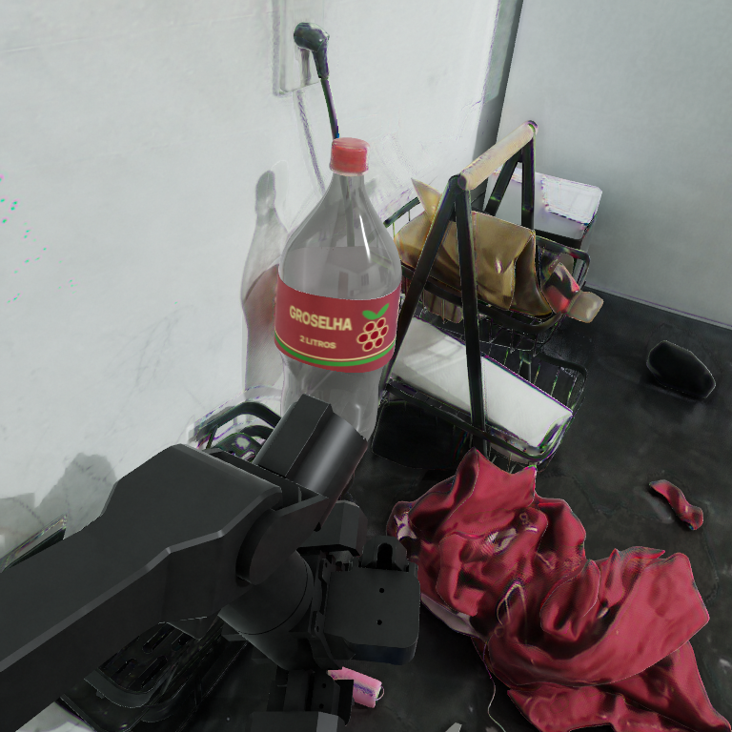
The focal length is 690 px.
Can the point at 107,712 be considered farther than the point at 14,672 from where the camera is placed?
Yes

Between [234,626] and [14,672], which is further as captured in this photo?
[234,626]

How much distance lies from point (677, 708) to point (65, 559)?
481 millimetres

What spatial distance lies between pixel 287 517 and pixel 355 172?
0.34 m

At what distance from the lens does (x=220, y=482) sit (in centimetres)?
32.1

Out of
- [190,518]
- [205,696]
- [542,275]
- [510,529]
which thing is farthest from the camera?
[542,275]

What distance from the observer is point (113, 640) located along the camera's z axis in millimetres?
265

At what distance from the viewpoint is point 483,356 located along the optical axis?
2.447ft

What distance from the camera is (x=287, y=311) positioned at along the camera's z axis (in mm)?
634

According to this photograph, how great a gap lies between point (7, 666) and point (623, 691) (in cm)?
48.2

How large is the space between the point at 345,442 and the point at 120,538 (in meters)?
0.16

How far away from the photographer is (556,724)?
52.2 centimetres

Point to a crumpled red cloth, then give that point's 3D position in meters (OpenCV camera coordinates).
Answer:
[612,652], at (0.181, 0.210, 0.503)

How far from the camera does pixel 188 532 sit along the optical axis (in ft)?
0.95

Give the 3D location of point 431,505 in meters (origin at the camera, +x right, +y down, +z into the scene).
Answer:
(0.059, 0.127, 0.622)

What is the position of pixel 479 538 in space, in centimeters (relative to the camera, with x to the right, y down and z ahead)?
(10.0, 15.2, 60.2)

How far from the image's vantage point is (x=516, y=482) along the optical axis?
0.65 m

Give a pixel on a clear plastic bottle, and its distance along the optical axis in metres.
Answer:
[355, 303], 0.608 metres

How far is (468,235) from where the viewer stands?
596mm
